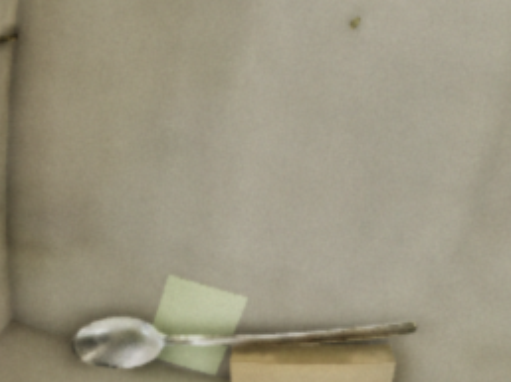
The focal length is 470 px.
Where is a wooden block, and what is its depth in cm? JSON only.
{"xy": [329, 381], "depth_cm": 20.9}
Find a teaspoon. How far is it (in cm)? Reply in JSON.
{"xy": [119, 353], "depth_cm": 21.7}
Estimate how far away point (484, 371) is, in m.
0.226
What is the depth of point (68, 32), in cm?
16.7
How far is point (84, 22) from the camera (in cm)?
16.6
